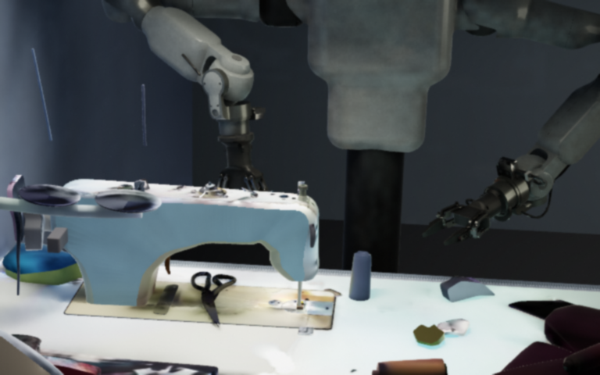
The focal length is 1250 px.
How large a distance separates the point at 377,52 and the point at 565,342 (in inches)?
28.65

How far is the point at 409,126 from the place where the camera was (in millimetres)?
2689

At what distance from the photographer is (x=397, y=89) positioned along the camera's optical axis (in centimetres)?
266.4

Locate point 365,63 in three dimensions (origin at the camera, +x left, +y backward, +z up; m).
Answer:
(-0.137, -2.635, 0.260)

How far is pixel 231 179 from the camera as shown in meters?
2.585

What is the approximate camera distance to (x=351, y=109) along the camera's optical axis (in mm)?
2690

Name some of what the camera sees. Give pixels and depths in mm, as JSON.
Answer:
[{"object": "dark grey disc", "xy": [51, 198], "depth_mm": 2162}, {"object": "slate-blue tapered cylinder", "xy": [358, 269], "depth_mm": 2522}]

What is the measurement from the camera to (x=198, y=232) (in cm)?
240.7

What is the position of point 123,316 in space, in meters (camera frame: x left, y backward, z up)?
(0.341, -2.424, -0.250)

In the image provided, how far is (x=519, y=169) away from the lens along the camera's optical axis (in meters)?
2.604

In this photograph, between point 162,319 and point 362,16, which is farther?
point 362,16

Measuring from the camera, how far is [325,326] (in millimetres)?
2404

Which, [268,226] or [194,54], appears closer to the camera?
[268,226]

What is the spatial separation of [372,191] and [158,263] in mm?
557

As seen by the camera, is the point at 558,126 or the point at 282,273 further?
the point at 558,126

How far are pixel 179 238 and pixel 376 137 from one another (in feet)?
1.752

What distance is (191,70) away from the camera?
2.573 meters

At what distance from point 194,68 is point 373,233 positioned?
1.880 ft
